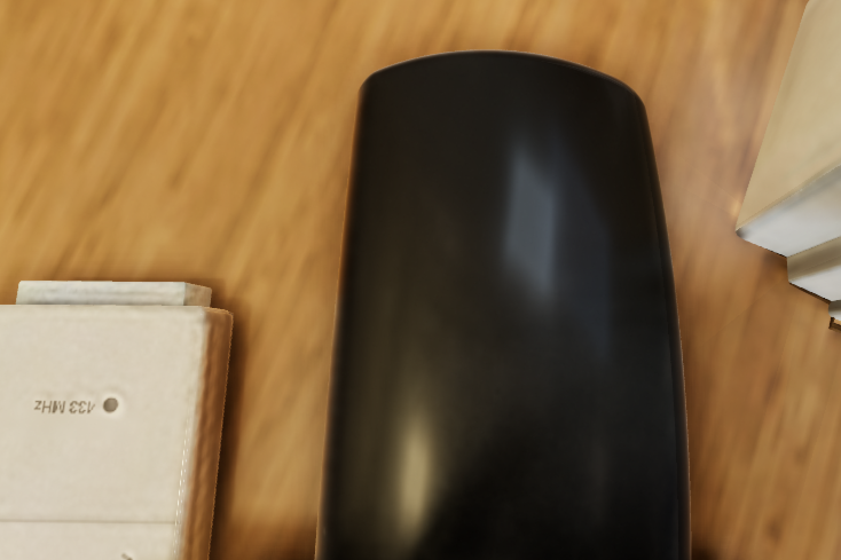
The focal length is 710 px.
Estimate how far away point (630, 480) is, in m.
0.115
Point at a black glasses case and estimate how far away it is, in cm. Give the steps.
Position in the image: (556, 502)
Edge pixels: (325, 410), (687, 426)
Apparent size = √((687 - 325)² + (426 - 410)²) = 362 px
Actual size ≈ 6.1 cm
Distance from the camera = focal length · actual size / apparent size = 710 · 6.1 / 362 = 12.0 cm
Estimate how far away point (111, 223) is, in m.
0.150
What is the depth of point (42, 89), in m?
0.158
